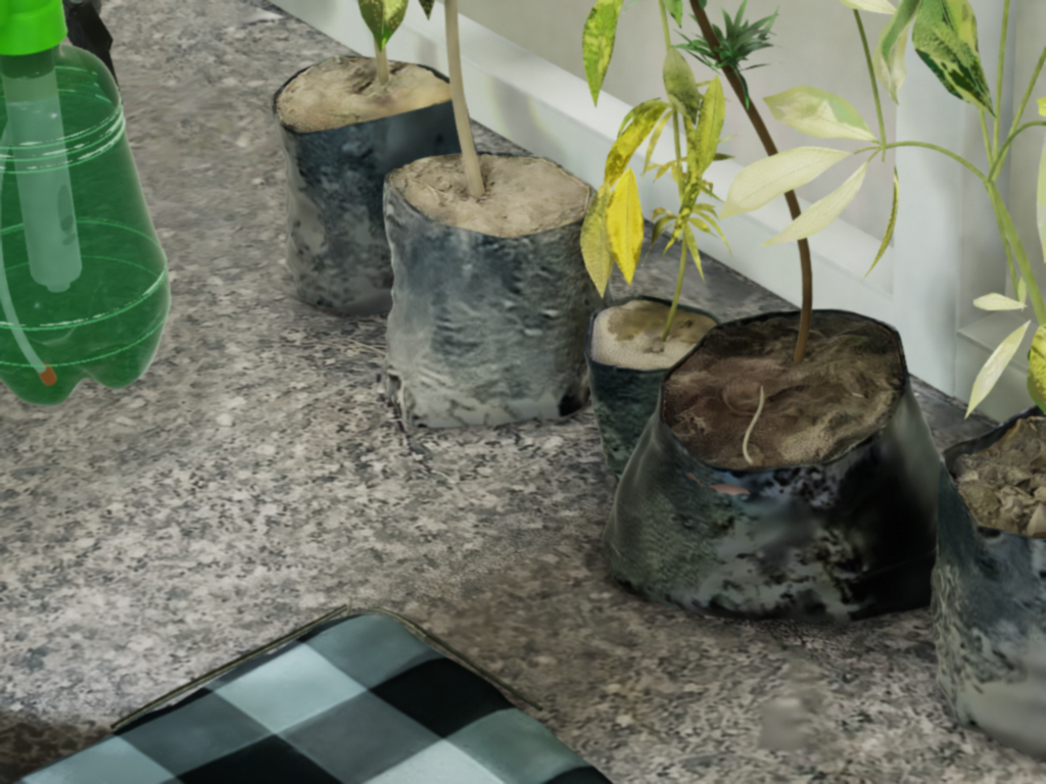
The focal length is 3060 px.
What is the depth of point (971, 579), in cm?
133.2
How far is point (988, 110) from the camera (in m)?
1.211
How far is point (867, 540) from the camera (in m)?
1.405
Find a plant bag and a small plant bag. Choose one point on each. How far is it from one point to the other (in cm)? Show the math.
Plant bag: at (838, 477), depth ≈ 137.2 cm
Small plant bag: at (630, 366), depth ≈ 149.3 cm
Gap in the image plane ≈ 10.2 cm
Depth gap = 149.3 - 137.2 = 12.1 cm
Distance = sqrt(gap in the image plane^2 + depth gap^2) = sqrt(10.2^2 + 12.1^2) = 15.8 cm
